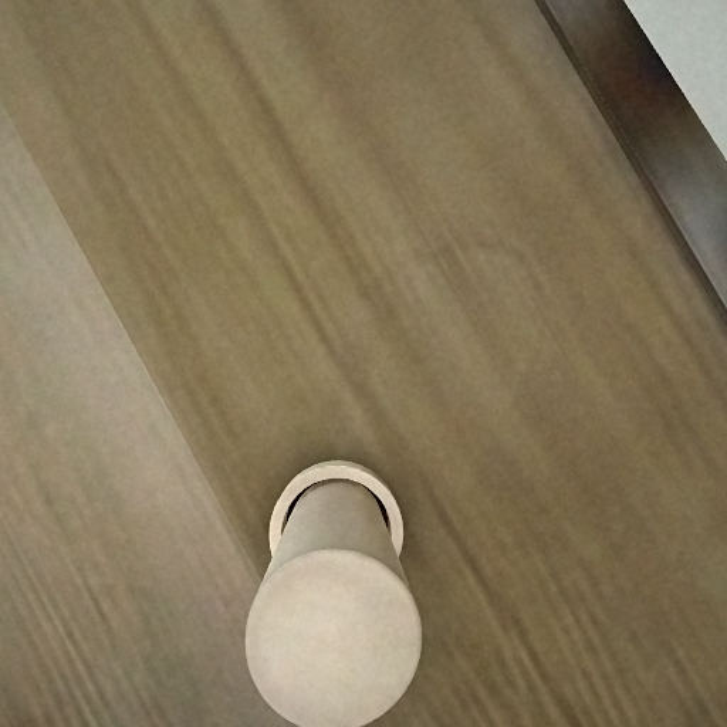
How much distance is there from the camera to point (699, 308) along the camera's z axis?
189 millimetres

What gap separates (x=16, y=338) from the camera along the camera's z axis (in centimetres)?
17.9

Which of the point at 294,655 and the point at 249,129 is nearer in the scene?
the point at 294,655

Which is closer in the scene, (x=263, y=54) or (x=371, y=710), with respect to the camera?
(x=371, y=710)

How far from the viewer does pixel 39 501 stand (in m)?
0.176

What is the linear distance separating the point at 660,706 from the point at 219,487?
16.0 cm

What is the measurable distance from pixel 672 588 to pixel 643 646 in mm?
21

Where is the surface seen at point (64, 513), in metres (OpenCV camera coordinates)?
(-0.095, 0.048, 0.176)

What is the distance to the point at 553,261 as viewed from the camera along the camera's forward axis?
188 mm

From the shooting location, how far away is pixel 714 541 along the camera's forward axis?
0.184 m

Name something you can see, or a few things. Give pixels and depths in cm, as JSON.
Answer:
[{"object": "wooden ring", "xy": [318, 470], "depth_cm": 16.6}, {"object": "tall wooden cylinder", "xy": [325, 584], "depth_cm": 9.2}]

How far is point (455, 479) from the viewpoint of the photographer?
182mm

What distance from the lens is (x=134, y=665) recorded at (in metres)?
0.174

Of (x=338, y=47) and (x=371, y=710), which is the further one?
(x=338, y=47)

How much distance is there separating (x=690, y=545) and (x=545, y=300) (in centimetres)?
9.4

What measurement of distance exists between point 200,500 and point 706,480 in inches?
6.57

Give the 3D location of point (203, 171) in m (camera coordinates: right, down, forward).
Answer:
(-0.053, -0.064, 0.185)

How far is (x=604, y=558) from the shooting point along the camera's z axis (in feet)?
0.597
